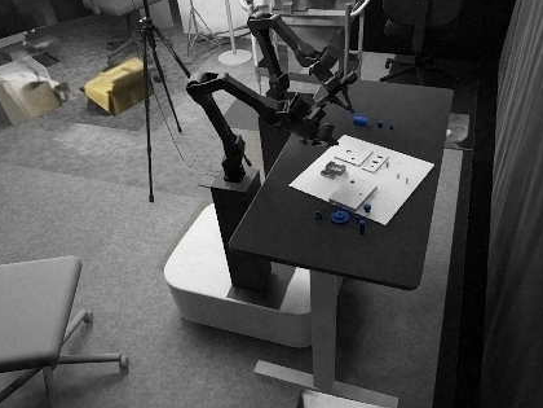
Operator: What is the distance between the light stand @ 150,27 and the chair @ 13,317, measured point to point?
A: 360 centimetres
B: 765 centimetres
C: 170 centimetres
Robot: C: 170 centimetres
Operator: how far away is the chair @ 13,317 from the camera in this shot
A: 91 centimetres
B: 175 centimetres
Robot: B: 175 centimetres
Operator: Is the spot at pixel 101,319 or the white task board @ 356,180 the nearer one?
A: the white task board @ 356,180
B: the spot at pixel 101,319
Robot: A: the white task board @ 356,180
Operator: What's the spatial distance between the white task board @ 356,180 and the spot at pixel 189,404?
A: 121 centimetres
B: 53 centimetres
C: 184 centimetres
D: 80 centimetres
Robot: A: 121 centimetres
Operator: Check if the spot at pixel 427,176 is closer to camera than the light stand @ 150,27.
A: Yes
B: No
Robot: A: Yes
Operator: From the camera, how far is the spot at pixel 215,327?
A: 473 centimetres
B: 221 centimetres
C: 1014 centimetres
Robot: B: 221 centimetres
